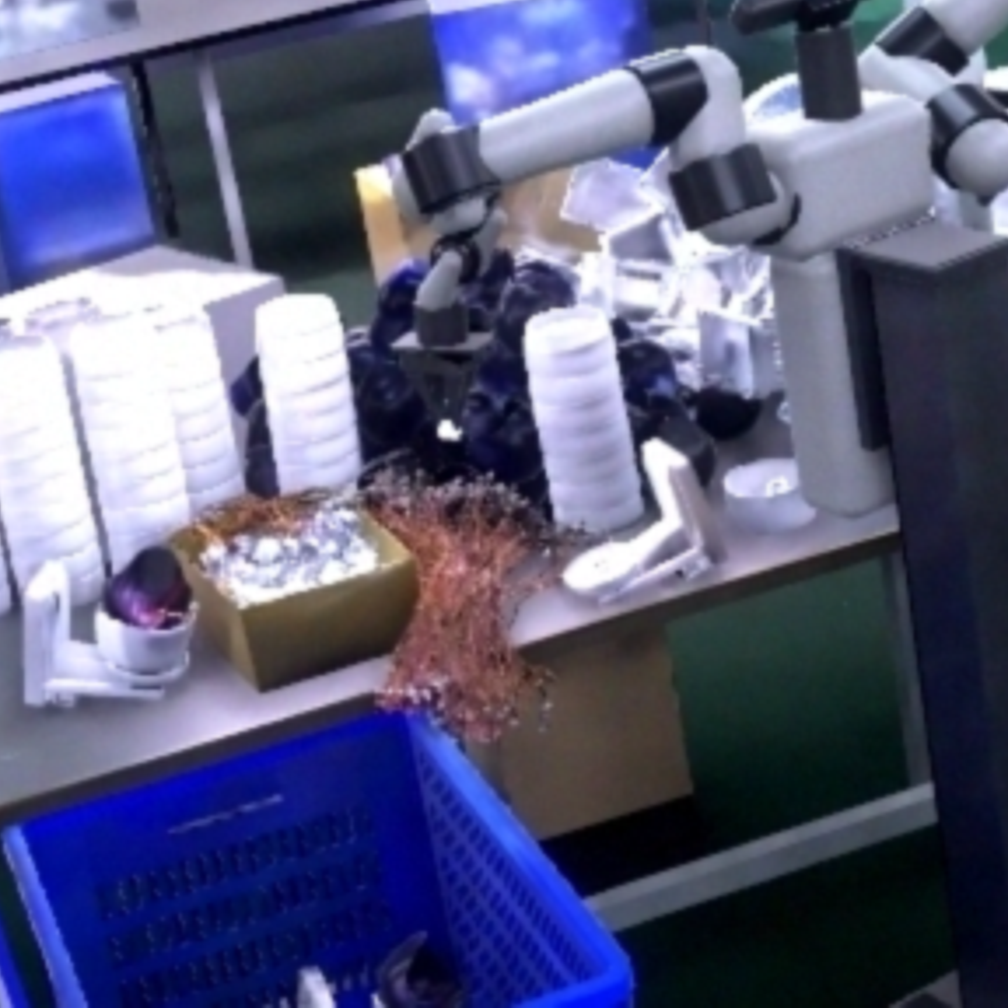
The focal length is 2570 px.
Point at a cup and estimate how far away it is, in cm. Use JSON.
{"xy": [299, 337], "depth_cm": 314.0}
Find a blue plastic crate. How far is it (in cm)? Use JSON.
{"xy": [432, 880], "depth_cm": 286.5}
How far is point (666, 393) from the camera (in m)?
3.242
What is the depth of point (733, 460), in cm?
324.9
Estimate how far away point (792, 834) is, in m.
3.533
